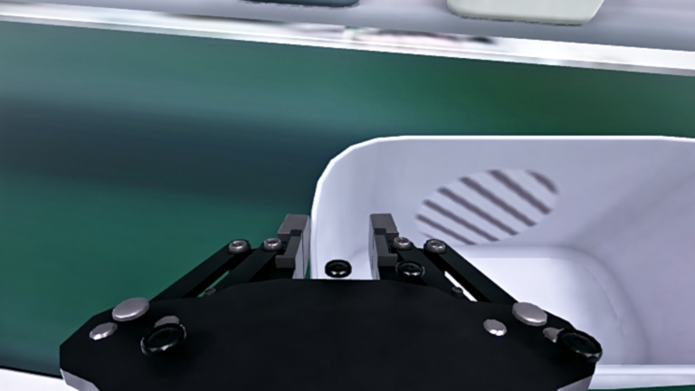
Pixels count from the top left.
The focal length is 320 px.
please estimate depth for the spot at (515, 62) 38.9 cm
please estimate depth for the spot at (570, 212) 20.2 cm
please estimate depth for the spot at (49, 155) 30.1 cm
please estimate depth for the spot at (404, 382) 4.8 cm
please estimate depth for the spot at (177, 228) 25.6 cm
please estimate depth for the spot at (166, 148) 30.6 cm
